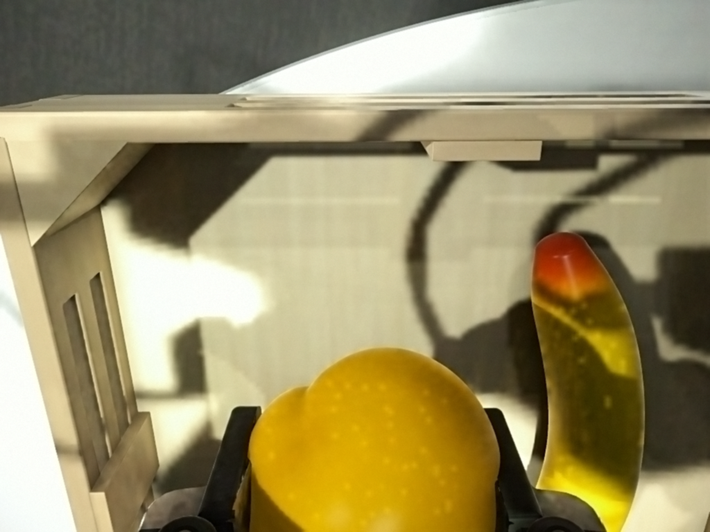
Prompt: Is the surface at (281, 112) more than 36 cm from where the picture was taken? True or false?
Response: False.

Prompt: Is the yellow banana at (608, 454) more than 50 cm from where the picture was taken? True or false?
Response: False.

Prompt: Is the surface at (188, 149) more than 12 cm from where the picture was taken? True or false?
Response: True.

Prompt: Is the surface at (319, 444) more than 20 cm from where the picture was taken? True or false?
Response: False.

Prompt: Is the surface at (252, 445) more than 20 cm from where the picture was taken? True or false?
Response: False.

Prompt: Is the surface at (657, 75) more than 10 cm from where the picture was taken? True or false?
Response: True.

